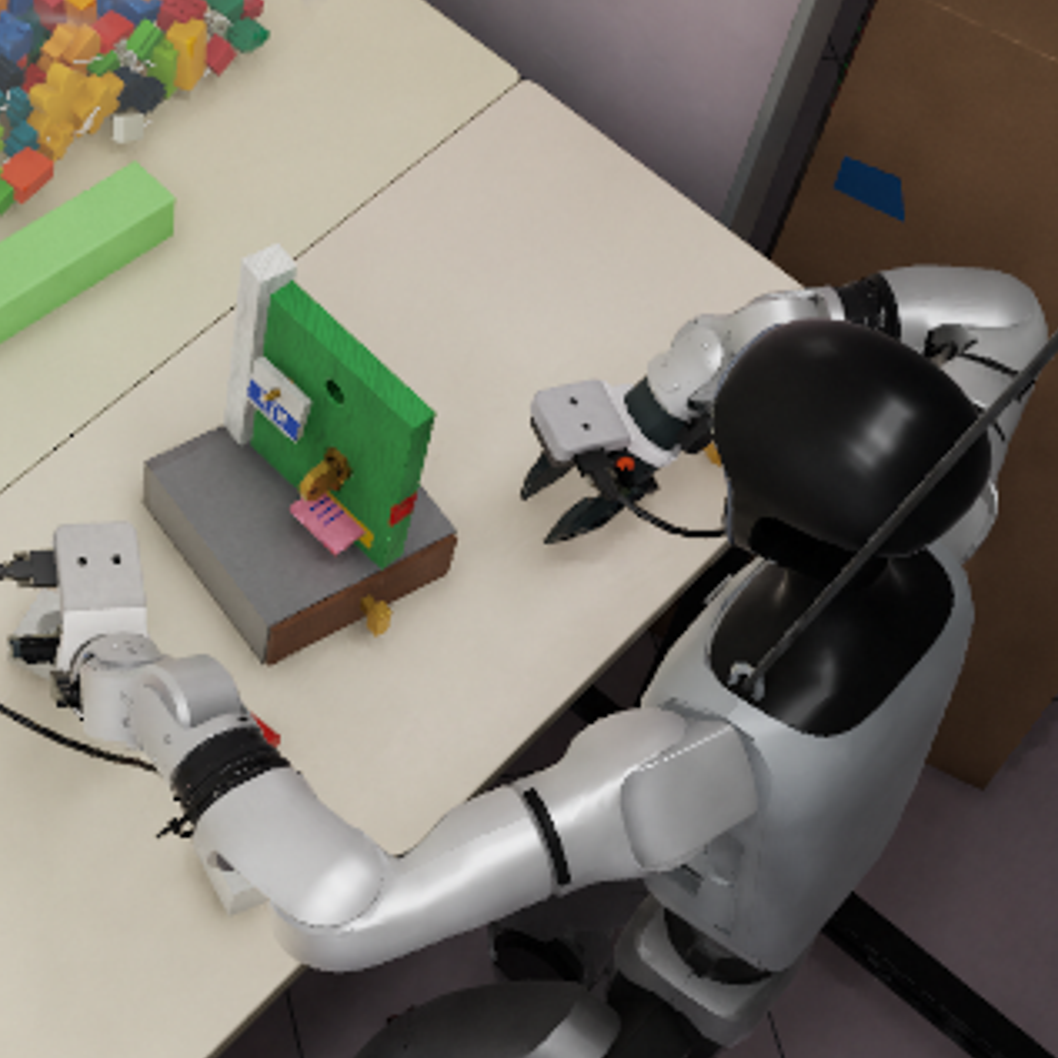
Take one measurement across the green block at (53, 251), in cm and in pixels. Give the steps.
True size ~ 5.9 cm
Endpoints: (34, 220), (80, 293)
Size in pixels = sqrt((80 - 34)**2 + (293 - 220)**2) = 86 px
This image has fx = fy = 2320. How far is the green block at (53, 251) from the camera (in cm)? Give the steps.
Distance = focal length * true size / size in pixels = 2320 * 5.9 / 86 = 159.2 cm
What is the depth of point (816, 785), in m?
1.29
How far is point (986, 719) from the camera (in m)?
2.44
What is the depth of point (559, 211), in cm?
181.4
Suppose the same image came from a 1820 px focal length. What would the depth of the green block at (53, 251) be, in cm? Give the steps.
Distance = focal length * true size / size in pixels = 1820 * 5.9 / 86 = 124.9 cm
